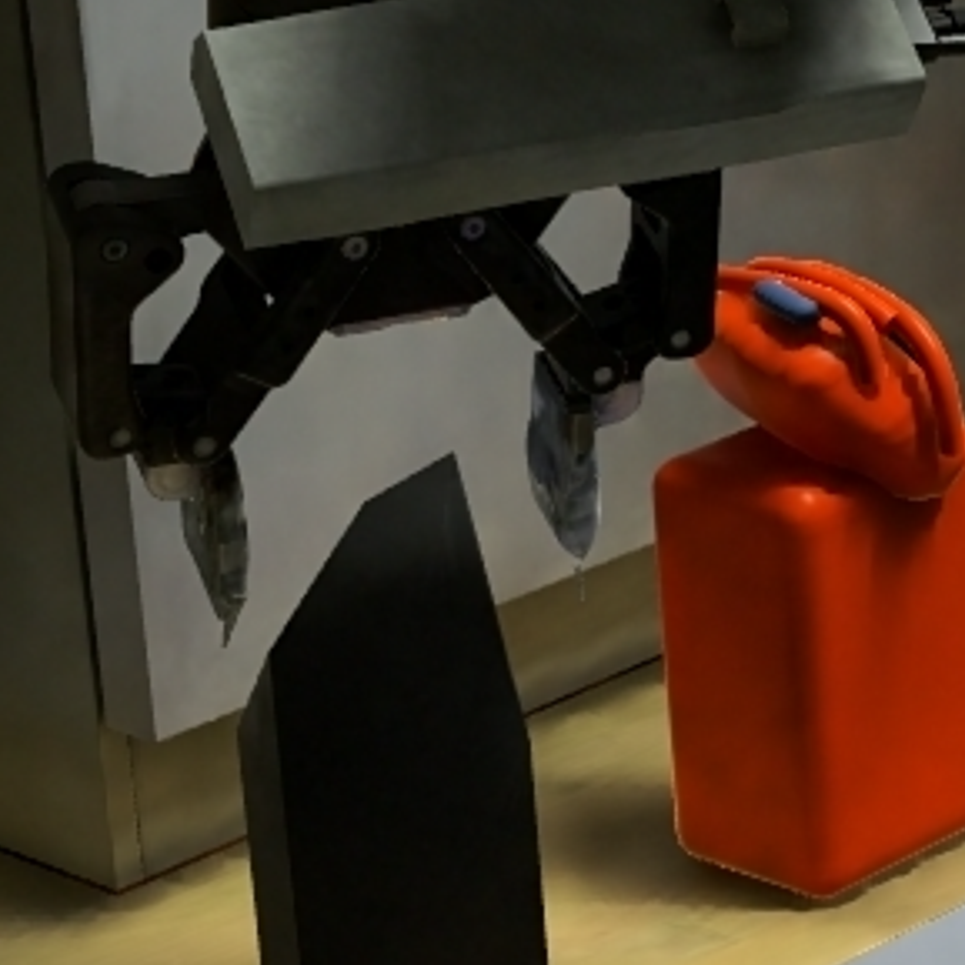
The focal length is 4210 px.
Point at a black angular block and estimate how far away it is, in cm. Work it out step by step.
Pixel: (375, 649)
Opposite edges: (241, 776), (530, 746)
Span in pixels = √((530 - 241)² + (776 - 746)²) = 291 px
True span ≈ 6.9 cm
Depth = focal length · true span / span in pixels = 4210 · 6.9 / 291 = 99.8 cm
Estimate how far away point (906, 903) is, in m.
1.04
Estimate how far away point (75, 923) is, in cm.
105.6
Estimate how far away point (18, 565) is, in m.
1.06
